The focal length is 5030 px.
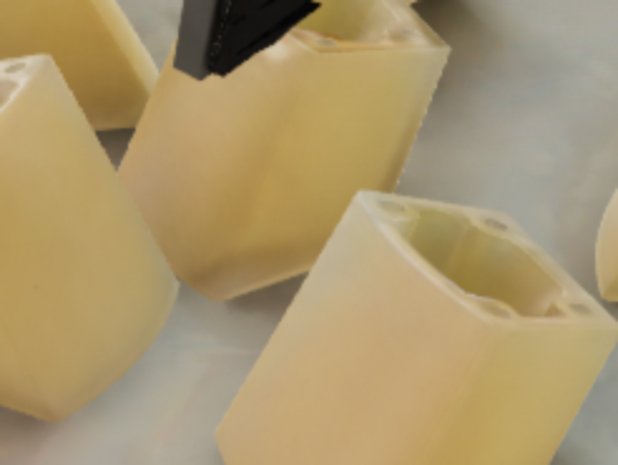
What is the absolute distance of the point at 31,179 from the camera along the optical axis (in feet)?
2.185

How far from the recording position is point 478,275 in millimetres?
650

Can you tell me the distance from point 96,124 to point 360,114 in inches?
2.18

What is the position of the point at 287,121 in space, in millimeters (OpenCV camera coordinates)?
(-3, -15, 680)

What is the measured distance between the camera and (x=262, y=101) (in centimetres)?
68.4

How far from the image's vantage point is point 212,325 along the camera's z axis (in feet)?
2.240

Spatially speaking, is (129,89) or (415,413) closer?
(415,413)

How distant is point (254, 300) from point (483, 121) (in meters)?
0.058

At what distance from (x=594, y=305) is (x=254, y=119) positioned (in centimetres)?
6.8

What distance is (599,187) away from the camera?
0.712 meters

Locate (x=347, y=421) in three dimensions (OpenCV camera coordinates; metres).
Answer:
(0.005, 0.024, 0.634)

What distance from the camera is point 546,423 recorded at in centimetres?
63.6

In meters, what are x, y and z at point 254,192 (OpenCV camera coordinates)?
(-0.007, -0.005, 0.684)

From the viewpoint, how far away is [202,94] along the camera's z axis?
69.5 cm

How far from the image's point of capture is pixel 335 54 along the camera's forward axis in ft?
2.227

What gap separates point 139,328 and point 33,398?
0.022m

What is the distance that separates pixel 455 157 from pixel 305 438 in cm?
9.2

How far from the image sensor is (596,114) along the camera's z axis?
730 millimetres

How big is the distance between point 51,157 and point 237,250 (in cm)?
3.1
